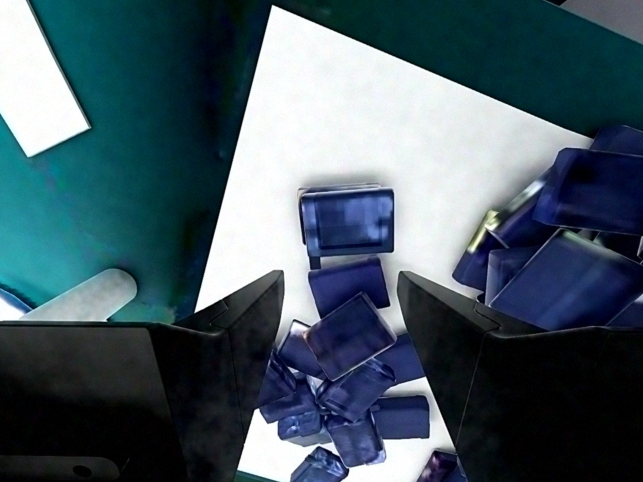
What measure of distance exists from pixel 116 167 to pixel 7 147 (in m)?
0.07

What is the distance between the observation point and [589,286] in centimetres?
10.8

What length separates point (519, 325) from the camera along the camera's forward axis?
0.204 feet

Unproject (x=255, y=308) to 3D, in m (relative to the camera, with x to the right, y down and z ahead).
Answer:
(-0.018, 0.019, 0.075)

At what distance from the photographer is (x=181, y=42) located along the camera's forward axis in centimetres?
14.2

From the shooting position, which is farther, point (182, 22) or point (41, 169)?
point (41, 169)

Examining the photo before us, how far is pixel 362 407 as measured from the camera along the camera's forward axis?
18.5 centimetres

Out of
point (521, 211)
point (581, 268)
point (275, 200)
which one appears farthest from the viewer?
point (275, 200)

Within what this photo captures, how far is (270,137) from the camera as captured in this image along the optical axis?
0.506ft

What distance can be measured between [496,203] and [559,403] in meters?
0.14

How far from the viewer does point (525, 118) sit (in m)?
0.15

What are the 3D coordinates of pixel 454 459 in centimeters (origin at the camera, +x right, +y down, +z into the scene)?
(11.3, 18.5, 22.9)

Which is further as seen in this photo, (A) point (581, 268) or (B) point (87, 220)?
(B) point (87, 220)

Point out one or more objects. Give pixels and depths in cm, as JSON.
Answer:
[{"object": "white strip", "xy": [12, 77], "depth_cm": 14.9}]

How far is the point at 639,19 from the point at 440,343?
118.8cm

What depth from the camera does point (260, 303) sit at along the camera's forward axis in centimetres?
7.9

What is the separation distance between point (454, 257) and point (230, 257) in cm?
14.6

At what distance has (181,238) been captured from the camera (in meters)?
0.18
